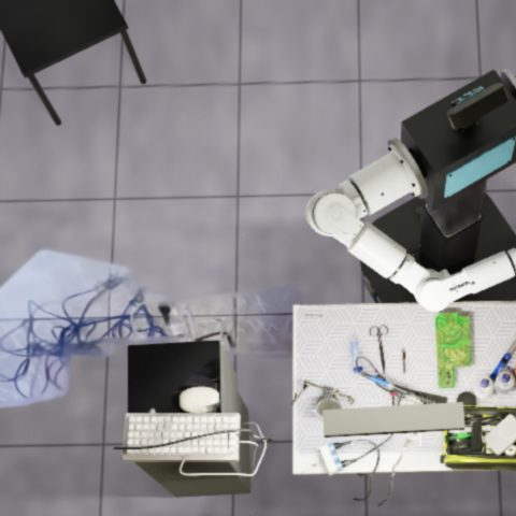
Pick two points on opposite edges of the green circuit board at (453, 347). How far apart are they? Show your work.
Actual span ~ 22.0 cm
Opposite edges: (452, 312), (455, 387)
Apparent span = sqrt((455 - 452)**2 + (387 - 312)**2) = 75 px
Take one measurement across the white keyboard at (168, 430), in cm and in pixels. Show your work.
Actual span ~ 28.5 cm
Opposite edges: (124, 430), (224, 430)
Apparent span = 224 - 124 = 100 px
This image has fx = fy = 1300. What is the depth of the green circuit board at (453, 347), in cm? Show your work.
Distance from the camera = focal length * actual span / apparent span = 1300 * 22.0 / 75 = 381.3 cm
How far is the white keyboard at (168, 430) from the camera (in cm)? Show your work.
Distance from the camera = focal length * actual span / apparent span = 1300 * 28.5 / 100 = 370.5 cm
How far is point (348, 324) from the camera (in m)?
3.824
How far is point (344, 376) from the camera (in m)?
3.776
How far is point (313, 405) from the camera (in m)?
3.753
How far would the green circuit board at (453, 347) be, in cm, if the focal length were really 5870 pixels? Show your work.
Distance from the camera = focal length * actual span / apparent span = 5870 * 22.0 / 75 = 1721.9 cm
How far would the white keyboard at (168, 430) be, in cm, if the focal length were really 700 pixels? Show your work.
Distance from the camera = focal length * actual span / apparent span = 700 * 28.5 / 100 = 199.5 cm
